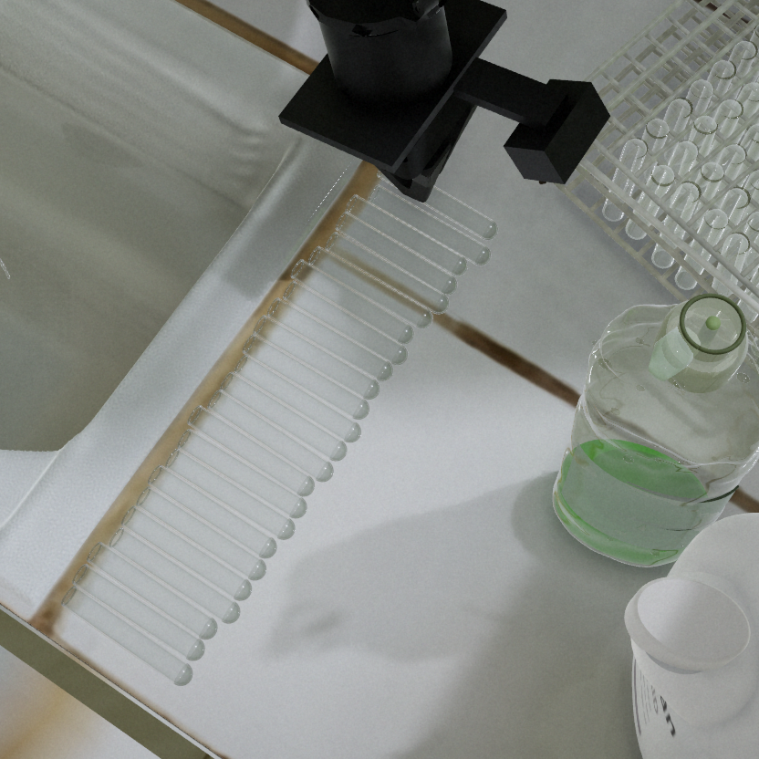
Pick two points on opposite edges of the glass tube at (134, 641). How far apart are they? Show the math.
True size ≈ 7.3 cm
Opposite edges: (65, 593), (190, 680)
Apparent size = √((190 - 65)² + (680 - 593)²) = 152 px
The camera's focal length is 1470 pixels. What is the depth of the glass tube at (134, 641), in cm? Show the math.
Distance from the camera = focal length · true size / apparent size = 1470 · 7.3 / 152 = 70.6 cm
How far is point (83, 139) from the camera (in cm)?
88.8
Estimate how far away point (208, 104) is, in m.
0.828
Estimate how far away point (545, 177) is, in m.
0.661
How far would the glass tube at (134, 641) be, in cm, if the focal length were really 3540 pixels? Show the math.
Distance from the camera = focal length · true size / apparent size = 3540 · 7.3 / 152 = 170.0 cm
